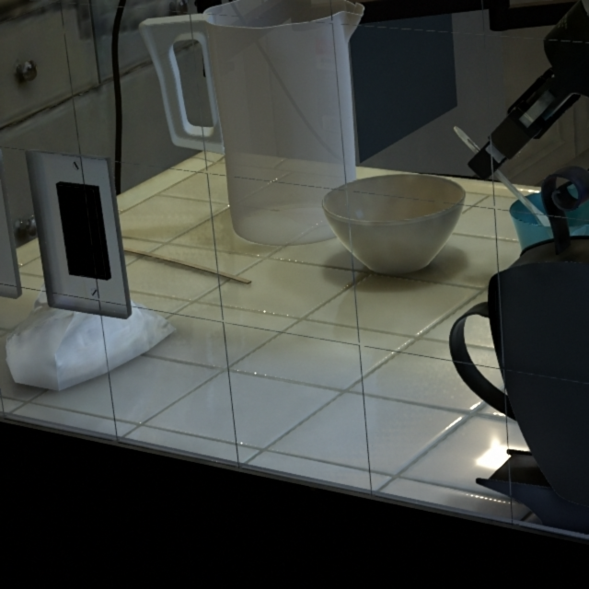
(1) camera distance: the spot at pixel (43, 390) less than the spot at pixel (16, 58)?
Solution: Yes
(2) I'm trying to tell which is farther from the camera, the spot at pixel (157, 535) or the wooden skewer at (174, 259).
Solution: The wooden skewer at (174, 259)
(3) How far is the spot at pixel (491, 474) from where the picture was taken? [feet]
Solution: About 5.0 feet
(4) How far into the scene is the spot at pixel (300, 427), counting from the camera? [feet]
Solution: About 5.3 feet
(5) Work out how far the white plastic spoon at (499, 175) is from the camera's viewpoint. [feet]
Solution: About 6.0 feet
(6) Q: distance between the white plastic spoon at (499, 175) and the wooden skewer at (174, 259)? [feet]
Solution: About 1.0 feet
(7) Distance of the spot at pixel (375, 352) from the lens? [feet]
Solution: About 5.7 feet
